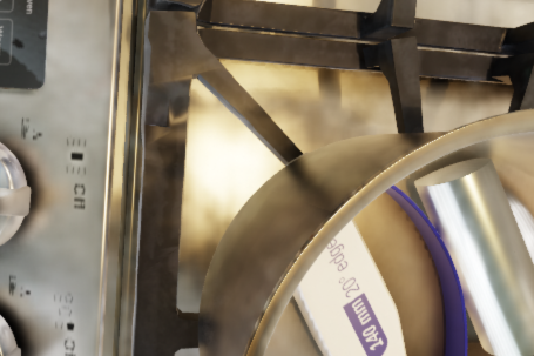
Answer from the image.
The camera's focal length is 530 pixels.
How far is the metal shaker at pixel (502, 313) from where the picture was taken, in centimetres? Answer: 21 cm
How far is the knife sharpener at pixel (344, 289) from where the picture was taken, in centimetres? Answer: 21 cm
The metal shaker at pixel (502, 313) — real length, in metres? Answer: 0.08 m
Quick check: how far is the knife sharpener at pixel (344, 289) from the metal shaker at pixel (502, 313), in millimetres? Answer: 64 mm
